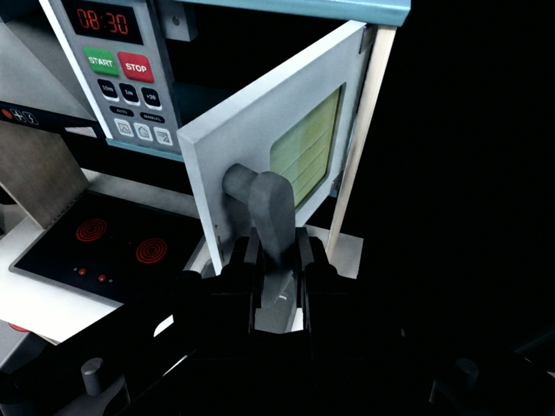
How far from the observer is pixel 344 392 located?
2.40 inches

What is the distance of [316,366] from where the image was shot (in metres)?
0.066

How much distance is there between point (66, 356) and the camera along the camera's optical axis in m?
0.079

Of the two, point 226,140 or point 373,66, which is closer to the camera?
point 226,140

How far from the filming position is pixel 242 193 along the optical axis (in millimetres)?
118

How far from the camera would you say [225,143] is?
0.114 meters

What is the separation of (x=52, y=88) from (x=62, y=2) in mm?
106

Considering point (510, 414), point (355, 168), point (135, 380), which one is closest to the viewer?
point (510, 414)

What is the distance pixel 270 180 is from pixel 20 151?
0.548 metres

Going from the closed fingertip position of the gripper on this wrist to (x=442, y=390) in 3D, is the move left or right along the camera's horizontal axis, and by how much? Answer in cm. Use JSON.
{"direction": "right", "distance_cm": 4.1}

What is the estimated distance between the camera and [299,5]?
0.566 feet

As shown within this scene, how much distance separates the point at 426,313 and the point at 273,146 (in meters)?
0.098

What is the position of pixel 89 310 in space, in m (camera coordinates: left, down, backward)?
(0.278, 0.152, -0.462)

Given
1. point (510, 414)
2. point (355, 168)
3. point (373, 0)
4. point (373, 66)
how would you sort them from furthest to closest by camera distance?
point (355, 168) → point (373, 66) → point (373, 0) → point (510, 414)

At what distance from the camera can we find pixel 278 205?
0.116 m

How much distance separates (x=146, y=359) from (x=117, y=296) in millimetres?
440

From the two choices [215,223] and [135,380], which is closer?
[135,380]

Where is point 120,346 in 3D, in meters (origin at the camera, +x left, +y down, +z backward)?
(0.043, 0.038, -0.085)

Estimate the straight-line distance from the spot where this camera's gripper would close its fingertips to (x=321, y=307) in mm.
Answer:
68

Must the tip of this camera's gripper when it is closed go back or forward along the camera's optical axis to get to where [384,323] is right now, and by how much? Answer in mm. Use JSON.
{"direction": "back", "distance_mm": 41}

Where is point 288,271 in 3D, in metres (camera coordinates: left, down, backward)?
(-0.005, 0.031, -0.153)

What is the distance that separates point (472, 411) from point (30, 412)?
0.100 m

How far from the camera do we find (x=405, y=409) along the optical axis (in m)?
0.066

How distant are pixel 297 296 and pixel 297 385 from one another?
0.057 m

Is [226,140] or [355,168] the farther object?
[355,168]

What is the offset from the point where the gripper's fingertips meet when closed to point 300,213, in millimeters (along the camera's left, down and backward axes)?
(-16, -17, -68)

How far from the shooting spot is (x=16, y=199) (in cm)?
49.6
